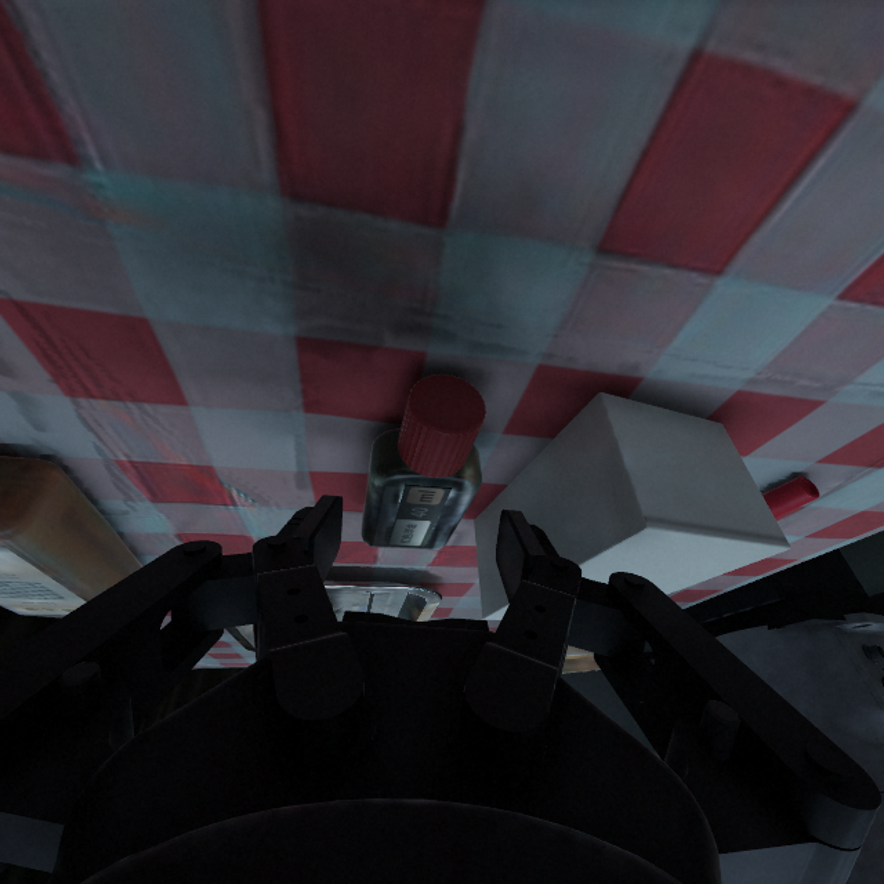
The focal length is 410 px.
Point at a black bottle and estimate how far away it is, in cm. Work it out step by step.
Location: (417, 497)
Edges: (366, 484), (473, 499)
Span in the image = sqrt((473 - 366)^2 + (499 - 484)^2) = 108 px
Real span: about 4.4 cm
Distance = focal length * real span / span in the image = 410 * 4.4 / 108 = 16.7 cm
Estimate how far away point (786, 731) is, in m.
0.07
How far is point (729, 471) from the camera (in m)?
0.15
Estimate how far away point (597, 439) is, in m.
0.15
